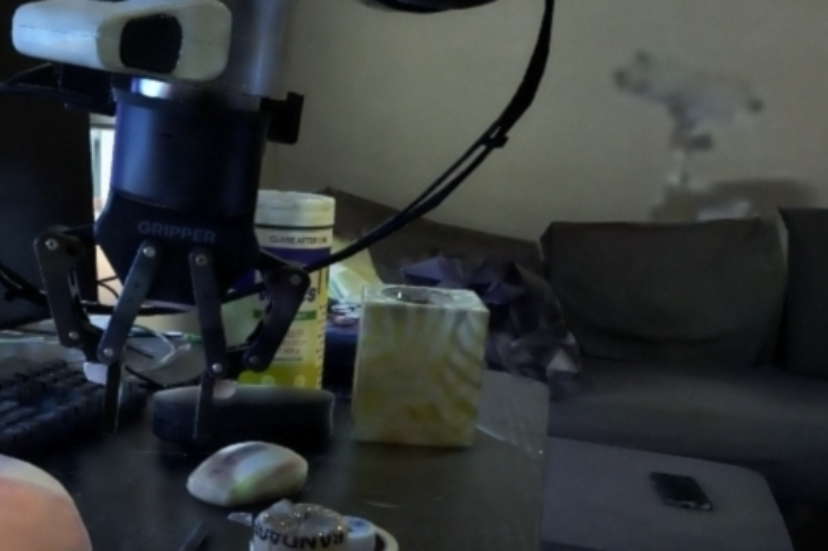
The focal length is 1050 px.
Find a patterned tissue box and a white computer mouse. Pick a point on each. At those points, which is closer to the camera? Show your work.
Patterned tissue box: at (404, 395), depth ≈ 95.5 cm
White computer mouse: at (216, 475), depth ≈ 78.8 cm
Comparison: 78.8 < 95.5
Closer: white computer mouse
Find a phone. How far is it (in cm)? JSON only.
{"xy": [679, 485], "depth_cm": 182.9}
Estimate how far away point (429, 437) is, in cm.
96.7
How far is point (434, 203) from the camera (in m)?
0.627
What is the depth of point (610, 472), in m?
1.896
